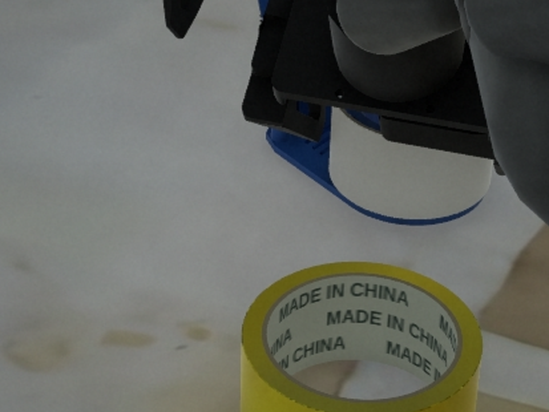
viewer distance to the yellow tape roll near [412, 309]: 69.9 cm
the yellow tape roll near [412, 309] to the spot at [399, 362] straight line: 3.2 cm
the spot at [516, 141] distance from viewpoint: 37.0 cm
